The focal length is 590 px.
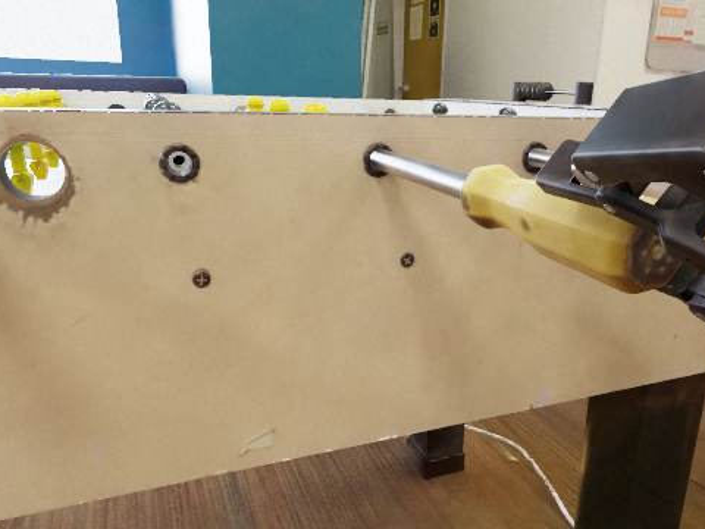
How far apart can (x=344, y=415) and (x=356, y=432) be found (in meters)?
0.023

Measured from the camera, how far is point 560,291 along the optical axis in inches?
22.20

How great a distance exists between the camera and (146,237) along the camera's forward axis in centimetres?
42.5

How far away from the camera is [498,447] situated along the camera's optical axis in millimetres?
1493

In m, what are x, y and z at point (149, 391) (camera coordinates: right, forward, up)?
(-0.154, 0.458, -0.097)

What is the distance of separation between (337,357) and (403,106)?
815 millimetres

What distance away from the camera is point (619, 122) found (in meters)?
0.155

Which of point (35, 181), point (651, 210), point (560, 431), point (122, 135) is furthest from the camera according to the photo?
point (560, 431)

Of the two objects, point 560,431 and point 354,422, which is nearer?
point 354,422

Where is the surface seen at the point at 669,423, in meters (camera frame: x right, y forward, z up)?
(0.401, 0.718, -0.202)

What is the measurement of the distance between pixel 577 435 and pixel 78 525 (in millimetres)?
1208

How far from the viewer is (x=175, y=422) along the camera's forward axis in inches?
18.56

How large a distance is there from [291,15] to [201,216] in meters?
1.730

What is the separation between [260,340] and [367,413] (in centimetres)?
12.6

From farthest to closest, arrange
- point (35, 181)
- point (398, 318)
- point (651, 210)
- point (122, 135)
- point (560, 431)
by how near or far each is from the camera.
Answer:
point (560, 431) > point (35, 181) > point (398, 318) > point (122, 135) > point (651, 210)

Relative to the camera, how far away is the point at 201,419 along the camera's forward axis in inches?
18.82

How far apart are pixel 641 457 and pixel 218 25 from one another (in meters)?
1.745

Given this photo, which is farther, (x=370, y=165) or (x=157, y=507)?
(x=157, y=507)

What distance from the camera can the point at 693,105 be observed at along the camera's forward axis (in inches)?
5.11

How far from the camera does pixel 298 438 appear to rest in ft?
1.682

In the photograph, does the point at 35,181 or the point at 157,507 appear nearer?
the point at 35,181

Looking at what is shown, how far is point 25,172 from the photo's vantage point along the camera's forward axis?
65.5 cm

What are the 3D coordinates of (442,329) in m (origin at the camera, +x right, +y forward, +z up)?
(0.083, 0.531, -0.060)
